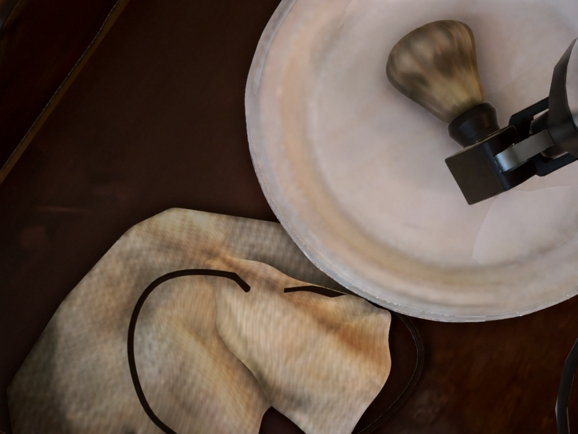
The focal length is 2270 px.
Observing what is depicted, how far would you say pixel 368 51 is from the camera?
140.2 centimetres

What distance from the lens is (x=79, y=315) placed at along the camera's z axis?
4.377ft

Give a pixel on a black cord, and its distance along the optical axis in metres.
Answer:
(147,407), 1.255 metres

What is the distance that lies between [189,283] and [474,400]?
0.186 meters

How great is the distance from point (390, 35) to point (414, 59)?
5.1 cm

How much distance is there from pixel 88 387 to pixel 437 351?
0.696 ft

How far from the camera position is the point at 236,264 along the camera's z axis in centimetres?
134.9

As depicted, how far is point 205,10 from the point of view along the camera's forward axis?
4.673ft

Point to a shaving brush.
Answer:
(424, 63)

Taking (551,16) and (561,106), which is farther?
(551,16)

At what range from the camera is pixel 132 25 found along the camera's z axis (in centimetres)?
142.0

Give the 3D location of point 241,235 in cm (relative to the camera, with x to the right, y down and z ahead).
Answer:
(-2.9, 1.1, 136.7)

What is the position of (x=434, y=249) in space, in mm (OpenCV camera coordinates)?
(88, 20, 1366)

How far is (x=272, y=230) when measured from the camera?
53.96 inches

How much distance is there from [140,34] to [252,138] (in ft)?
0.363

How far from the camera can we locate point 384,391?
1357 mm

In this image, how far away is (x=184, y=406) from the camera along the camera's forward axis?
1307 mm

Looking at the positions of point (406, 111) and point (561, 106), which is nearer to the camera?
point (561, 106)

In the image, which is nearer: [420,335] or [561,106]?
[561,106]
